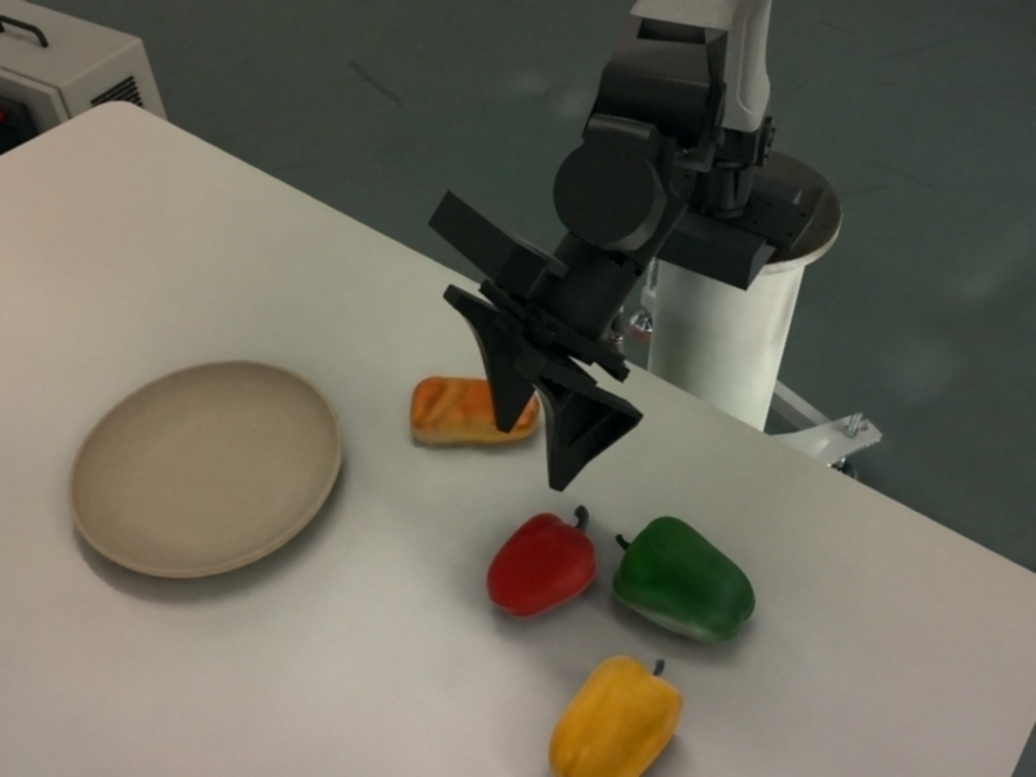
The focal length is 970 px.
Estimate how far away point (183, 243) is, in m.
1.036
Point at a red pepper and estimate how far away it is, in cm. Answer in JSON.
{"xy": [562, 566], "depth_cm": 70.0}
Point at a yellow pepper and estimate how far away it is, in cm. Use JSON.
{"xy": [597, 737], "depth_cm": 60.2}
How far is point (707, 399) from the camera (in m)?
1.304
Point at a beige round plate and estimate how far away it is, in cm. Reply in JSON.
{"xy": [256, 446], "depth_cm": 83.7}
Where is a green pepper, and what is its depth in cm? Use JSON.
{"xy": [688, 571], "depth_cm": 67.9}
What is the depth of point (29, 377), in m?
0.906
